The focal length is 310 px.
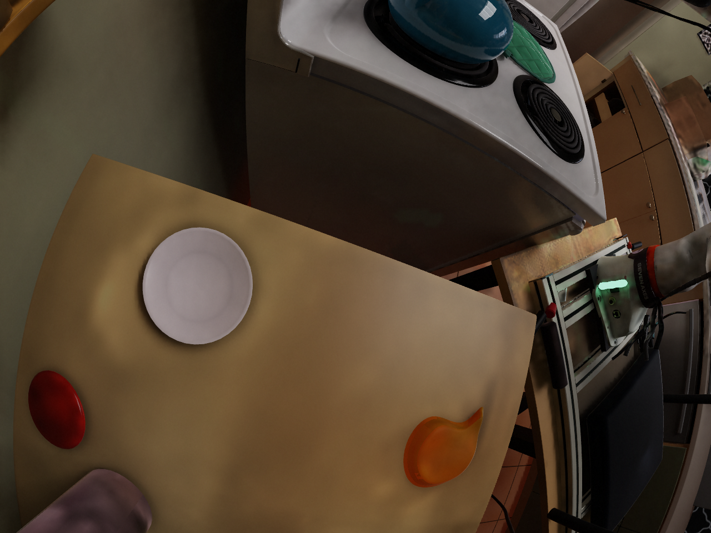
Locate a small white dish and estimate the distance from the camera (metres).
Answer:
[198,274], 0.231 metres

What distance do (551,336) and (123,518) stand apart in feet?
2.12

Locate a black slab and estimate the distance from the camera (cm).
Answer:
(625, 466), 44.1 cm

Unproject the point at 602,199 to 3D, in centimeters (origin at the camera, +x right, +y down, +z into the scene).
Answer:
(45.4, -12.3, 42.7)

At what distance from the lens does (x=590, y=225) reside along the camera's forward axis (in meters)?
1.44

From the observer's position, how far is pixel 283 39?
0.29 m

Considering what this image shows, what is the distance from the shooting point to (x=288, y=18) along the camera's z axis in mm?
279

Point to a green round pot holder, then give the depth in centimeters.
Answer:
(525, 52), 45.2 centimeters

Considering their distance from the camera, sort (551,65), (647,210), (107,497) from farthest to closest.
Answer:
(647,210) > (551,65) > (107,497)

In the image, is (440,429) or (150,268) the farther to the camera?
(440,429)

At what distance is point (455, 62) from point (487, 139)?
137 mm

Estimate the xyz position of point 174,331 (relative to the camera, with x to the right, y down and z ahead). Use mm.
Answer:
(-142, 51, 209)

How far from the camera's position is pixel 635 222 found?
1.12m

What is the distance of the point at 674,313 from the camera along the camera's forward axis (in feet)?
1.45

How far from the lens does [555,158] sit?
40.6 centimetres

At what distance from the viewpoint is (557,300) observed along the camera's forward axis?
20.49 inches

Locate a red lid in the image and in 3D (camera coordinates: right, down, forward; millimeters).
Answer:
(46, 405), at (-279, 126, 155)

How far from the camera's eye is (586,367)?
1.691 feet

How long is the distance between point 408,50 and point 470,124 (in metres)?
0.18

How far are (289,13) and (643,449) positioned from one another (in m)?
1.22

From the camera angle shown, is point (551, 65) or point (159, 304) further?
point (551, 65)
